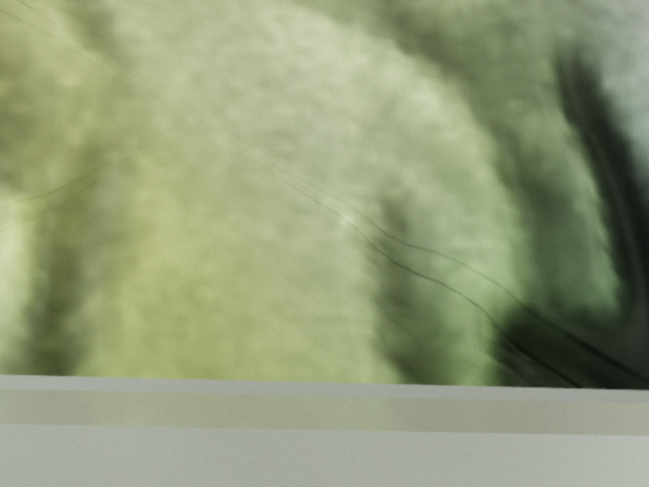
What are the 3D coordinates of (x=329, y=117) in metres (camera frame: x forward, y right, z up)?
(0.251, 0.001, 0.018)

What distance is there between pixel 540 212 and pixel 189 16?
0.187 feet

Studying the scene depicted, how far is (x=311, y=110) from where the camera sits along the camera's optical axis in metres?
0.251

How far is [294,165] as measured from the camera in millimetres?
246

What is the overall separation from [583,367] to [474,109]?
41mm

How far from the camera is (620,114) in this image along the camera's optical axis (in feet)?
0.864

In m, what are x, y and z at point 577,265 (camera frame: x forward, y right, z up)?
(0.247, 0.034, -0.003)

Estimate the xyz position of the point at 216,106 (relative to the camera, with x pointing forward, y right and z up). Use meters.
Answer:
(0.248, -0.015, 0.019)

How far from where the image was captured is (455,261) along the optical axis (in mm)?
243

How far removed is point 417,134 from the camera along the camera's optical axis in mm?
253

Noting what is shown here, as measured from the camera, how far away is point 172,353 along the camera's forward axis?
23.0cm

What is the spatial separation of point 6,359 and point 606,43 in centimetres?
10.3

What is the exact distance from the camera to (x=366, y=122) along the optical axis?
25.2cm

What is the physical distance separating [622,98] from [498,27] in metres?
0.021

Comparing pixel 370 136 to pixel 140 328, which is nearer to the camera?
pixel 140 328

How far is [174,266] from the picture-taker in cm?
23.5

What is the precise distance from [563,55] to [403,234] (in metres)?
0.042

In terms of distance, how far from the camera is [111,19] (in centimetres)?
25.2

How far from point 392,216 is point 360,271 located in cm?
1.0
